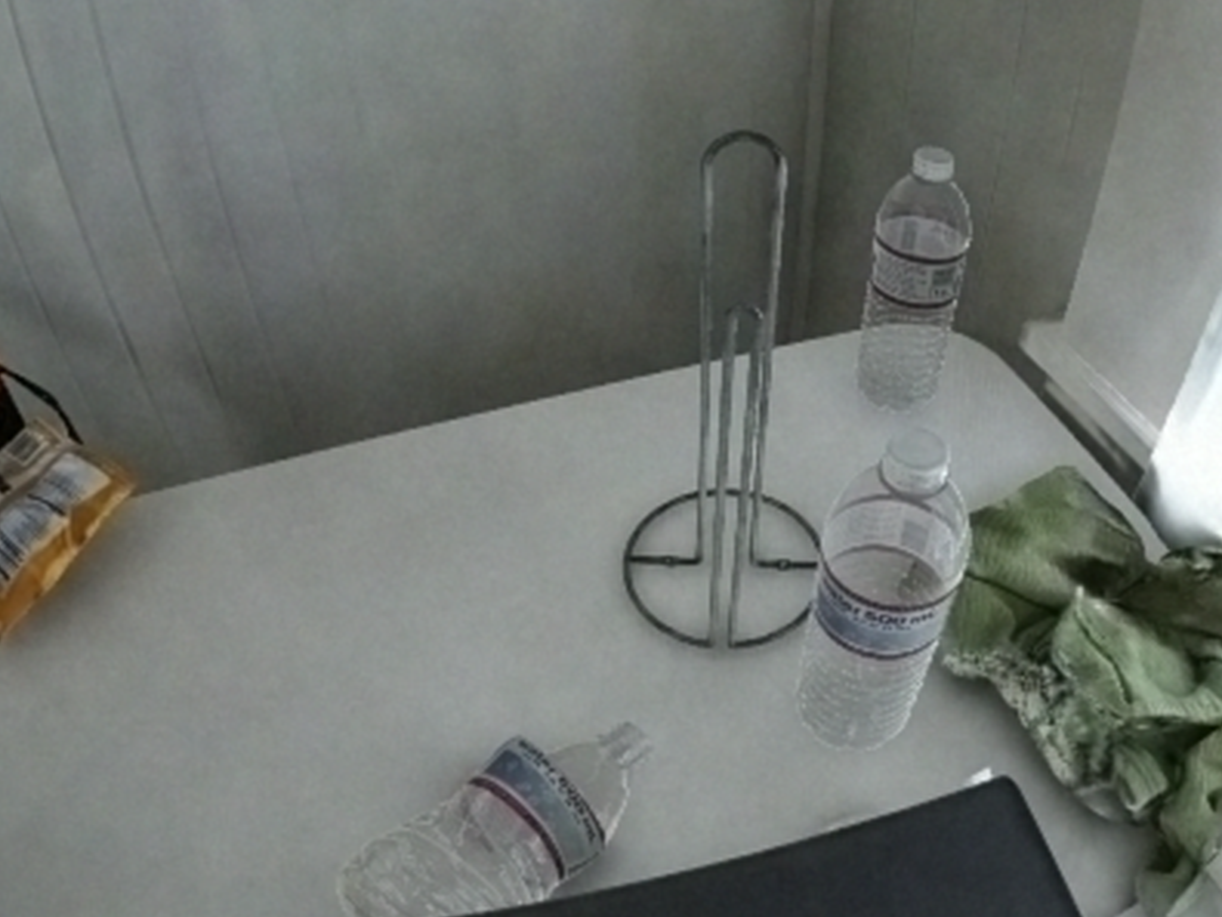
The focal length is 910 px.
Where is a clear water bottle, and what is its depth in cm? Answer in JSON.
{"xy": [874, 622], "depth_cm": 37.0}
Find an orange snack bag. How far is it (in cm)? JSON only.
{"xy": [20, 538], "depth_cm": 48.7}
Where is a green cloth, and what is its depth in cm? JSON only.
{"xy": [1192, 686], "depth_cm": 41.4}
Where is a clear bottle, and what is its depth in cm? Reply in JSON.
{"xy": [448, 872], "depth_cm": 33.5}
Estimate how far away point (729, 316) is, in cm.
34.8
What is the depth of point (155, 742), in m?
0.447
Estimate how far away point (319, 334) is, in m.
1.029
